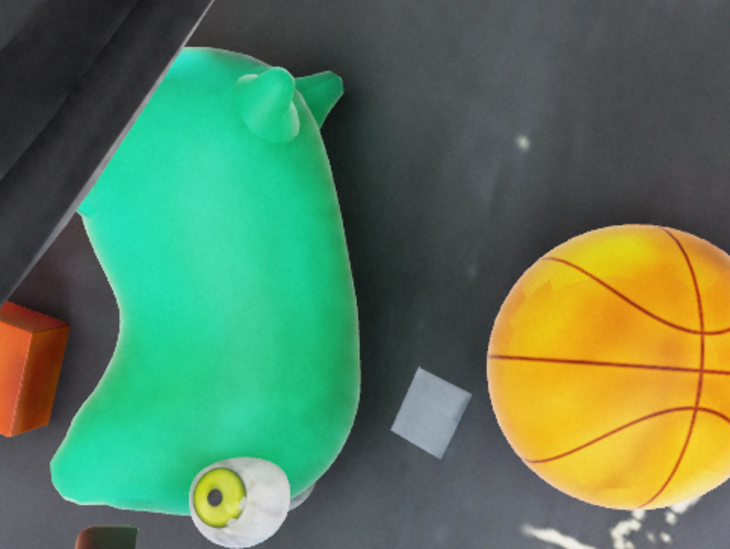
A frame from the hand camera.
* **nearer of the spot at (508, 27) and the orange toy basketball at pixel (632, 354):** the orange toy basketball at pixel (632, 354)
* **the green toy at pixel (185, 398) depth value:** 0.32 metres
* **the spot at (253, 416) distance to camera:** 0.32 metres
* **range to the spot at (35, 177):** 0.07 metres
* **the spot at (692, 371) camera depth:** 0.28 metres
